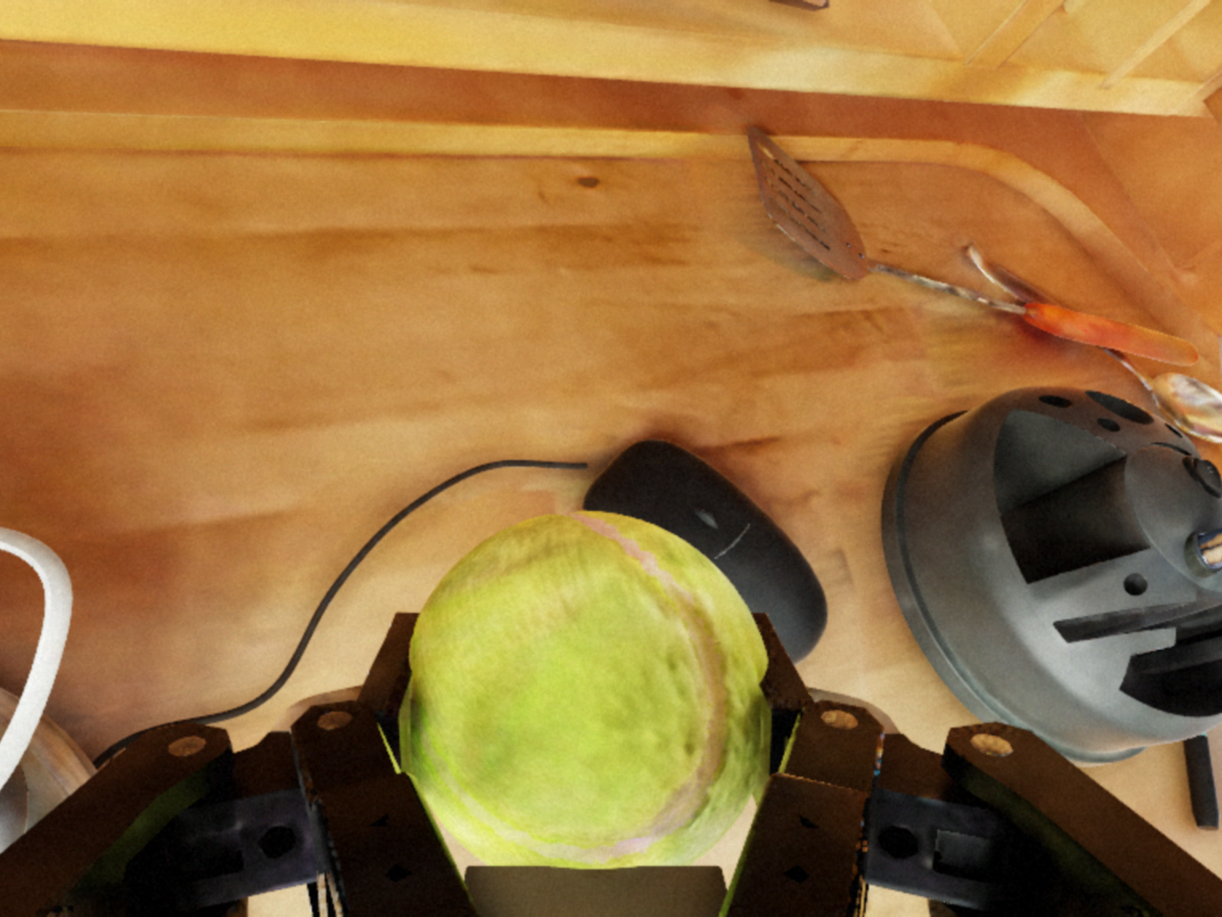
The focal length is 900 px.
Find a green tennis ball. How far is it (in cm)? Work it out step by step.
Pixel: (634, 643)
Opposite edges: (412, 690), (758, 690)
Size in the image = 758 - 412 = 346 px
Actual size ≈ 5.3 cm
Distance = focal length · actual size / size in the image = 900 · 5.3 / 346 = 13.8 cm
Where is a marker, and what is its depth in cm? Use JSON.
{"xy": [1203, 776], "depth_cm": 41.4}
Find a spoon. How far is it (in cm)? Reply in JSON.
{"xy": [1202, 414], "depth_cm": 54.8}
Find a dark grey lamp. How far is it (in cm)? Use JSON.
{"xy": [1148, 621], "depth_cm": 37.7}
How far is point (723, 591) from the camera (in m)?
0.144
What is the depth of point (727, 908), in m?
0.085
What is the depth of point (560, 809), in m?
0.126
